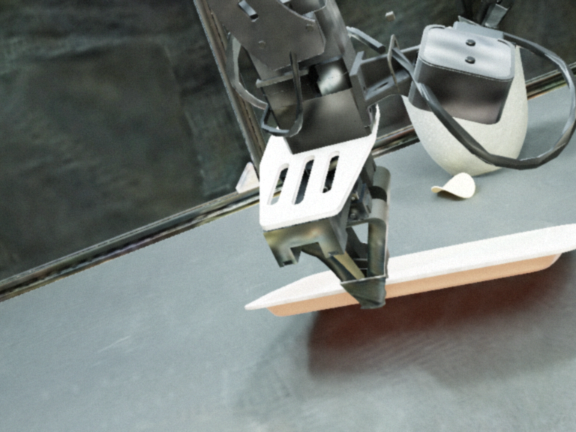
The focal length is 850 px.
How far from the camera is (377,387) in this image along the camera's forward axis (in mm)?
529

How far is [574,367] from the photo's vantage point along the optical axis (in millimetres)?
477

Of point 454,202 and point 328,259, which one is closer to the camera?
point 328,259

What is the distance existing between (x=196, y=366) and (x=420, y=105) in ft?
1.03

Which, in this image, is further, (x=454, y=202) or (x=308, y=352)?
(x=454, y=202)

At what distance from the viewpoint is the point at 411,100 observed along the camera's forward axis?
1.377ft

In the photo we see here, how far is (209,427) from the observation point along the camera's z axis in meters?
0.55

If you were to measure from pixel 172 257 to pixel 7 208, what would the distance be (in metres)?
0.22

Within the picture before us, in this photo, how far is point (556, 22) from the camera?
106.8 centimetres

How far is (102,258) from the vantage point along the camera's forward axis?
99.1 centimetres

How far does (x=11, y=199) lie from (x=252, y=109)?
0.29 meters

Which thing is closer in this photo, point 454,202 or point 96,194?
point 454,202

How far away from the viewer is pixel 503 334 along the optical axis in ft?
1.76

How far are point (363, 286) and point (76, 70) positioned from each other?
602 millimetres

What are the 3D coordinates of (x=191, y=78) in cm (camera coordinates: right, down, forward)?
(-11.6, -16.6, 103.5)

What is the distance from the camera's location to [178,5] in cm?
99.8

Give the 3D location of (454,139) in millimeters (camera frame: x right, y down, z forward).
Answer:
(160, -73, 815)
